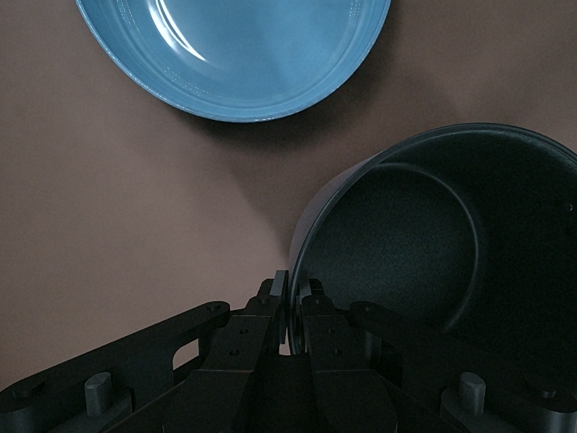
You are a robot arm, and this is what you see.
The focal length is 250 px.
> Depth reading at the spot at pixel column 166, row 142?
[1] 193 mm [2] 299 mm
1
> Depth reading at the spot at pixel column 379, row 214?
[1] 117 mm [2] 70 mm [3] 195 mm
3
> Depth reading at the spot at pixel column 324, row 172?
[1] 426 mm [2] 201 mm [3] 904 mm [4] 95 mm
2
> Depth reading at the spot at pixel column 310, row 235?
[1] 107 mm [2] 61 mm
1
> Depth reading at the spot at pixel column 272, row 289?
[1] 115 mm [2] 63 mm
1
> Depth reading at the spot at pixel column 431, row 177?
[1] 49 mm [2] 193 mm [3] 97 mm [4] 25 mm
2
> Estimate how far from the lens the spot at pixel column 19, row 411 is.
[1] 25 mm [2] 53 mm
2
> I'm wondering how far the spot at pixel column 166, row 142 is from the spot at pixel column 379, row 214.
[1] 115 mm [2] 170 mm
2
